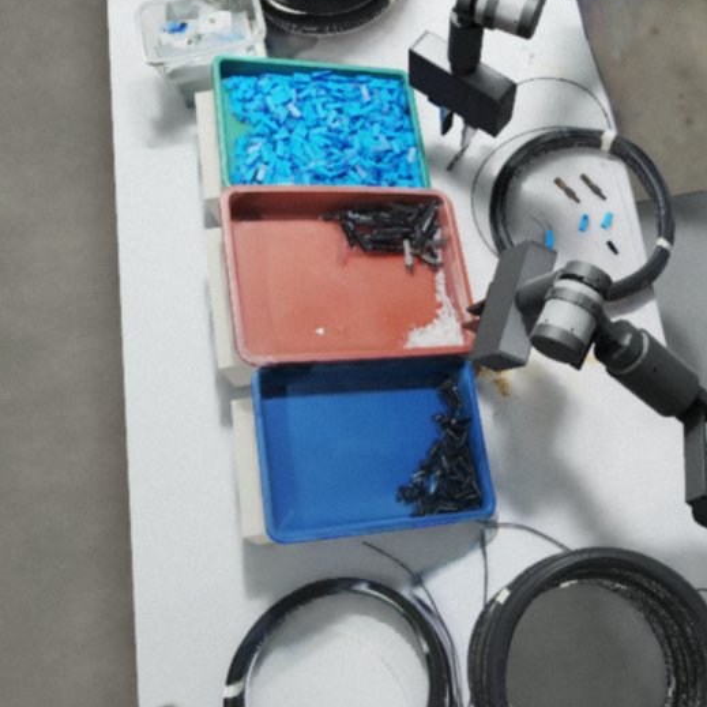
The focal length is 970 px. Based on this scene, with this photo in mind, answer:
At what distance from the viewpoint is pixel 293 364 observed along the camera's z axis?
130.3 cm

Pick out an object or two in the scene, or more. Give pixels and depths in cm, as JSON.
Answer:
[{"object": "blue tray", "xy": [367, 442], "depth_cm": 134.5}, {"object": "clear plastic box", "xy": [191, 38], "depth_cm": 150.2}, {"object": "red tray", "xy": [305, 269], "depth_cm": 141.0}, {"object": "black cable coil", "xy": [508, 617], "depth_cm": 100.4}, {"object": "green tray", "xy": [254, 67], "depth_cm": 147.2}]

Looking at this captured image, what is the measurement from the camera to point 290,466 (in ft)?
4.278

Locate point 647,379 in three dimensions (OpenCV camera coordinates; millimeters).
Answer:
(330, 30, 1071)

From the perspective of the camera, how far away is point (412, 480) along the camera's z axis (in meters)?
1.347

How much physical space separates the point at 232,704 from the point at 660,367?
0.682 meters

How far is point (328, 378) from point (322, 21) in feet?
2.020

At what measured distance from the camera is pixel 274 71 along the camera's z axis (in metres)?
1.486

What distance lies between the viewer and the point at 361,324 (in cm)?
140.3

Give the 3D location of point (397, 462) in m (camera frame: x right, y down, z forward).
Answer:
(0.060, 0.148, 1.349)

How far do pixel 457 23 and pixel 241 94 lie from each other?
396 mm

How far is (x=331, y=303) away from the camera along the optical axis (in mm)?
1402

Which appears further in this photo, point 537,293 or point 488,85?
point 488,85

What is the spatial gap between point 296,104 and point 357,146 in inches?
4.51

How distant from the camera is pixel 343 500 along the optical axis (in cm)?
131.0

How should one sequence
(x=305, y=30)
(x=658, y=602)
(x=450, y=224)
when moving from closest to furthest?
(x=658, y=602), (x=450, y=224), (x=305, y=30)

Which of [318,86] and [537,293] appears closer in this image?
[537,293]

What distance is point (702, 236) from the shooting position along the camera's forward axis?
1.867m
